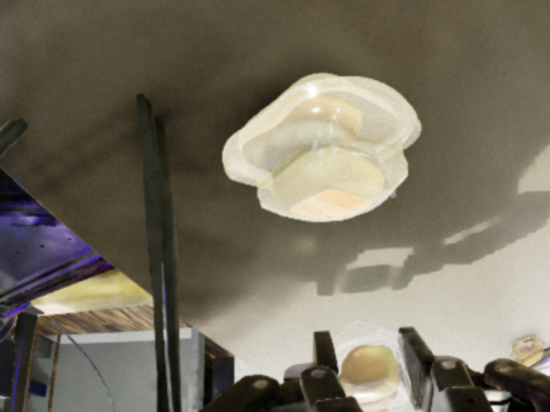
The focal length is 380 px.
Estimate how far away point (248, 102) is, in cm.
9.0
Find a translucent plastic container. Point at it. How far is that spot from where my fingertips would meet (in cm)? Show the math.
Where the fingertips would meet: pixel (363, 350), depth ≈ 16.3 cm
Translucent plastic container: pixel (304, 157), depth ≈ 7.0 cm
Forward = object depth - fingertip depth = 7.0 - 16.3 = -9.3 cm
Right of the fingertips ≈ -3.2 cm
Down from the fingertips ≈ -6.3 cm
Straight-line distance = sqrt(forward^2 + right^2 + down^2) = sqrt((-9.3)^2 + (-3.2)^2 + (-6.3)^2) = 11.7 cm
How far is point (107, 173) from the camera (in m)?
0.11
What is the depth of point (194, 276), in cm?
17.1
